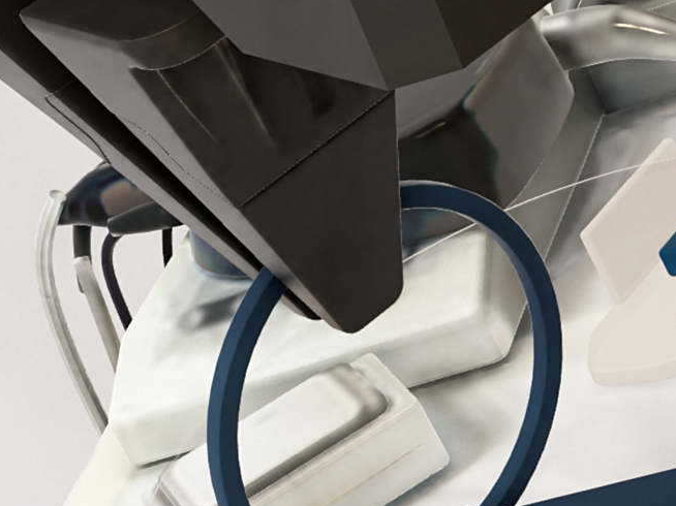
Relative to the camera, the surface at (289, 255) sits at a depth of 0.374 meters.
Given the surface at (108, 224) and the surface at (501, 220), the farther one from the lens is the surface at (108, 224).
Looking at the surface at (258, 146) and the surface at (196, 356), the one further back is the surface at (196, 356).
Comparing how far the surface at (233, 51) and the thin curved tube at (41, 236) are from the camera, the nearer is the surface at (233, 51).
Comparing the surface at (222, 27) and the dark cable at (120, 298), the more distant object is the dark cable at (120, 298).
